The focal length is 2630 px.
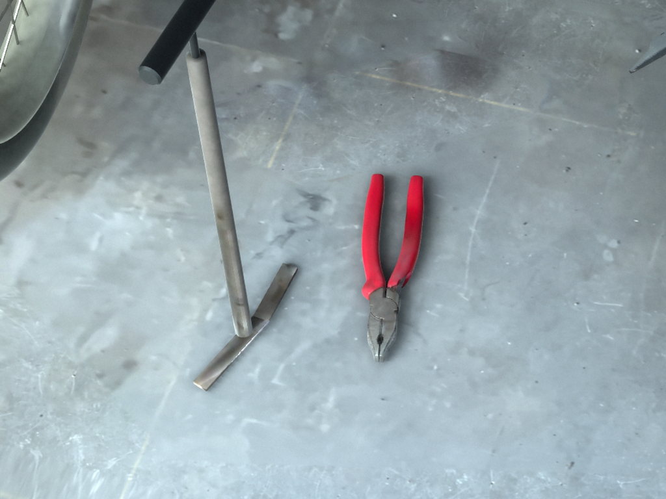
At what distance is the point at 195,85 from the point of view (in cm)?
240.1

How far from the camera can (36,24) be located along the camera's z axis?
2.83 metres

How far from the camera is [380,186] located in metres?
2.83

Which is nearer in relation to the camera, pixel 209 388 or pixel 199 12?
pixel 199 12

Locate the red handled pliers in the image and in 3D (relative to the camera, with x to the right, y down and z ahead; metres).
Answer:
(378, 308), at (0.048, 0.062, 2.742)

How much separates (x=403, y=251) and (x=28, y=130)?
0.41 meters

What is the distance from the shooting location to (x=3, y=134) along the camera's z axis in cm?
270.1

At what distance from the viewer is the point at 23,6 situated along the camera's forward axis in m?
2.82

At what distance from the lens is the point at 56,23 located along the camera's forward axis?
2.84m

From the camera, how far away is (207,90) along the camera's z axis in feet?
7.91

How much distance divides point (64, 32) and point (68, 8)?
2.9 centimetres

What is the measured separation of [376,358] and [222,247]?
218 millimetres

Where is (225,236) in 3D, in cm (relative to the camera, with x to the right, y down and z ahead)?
(-10.6, -1.3, 259.6)

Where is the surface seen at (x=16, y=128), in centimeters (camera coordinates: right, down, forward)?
(-32.8, -12.6, 273.1)

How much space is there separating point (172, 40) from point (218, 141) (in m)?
0.19

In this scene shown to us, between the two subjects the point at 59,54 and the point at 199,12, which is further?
the point at 59,54

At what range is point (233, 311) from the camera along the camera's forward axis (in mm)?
2710

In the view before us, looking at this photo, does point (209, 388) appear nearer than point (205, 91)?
No
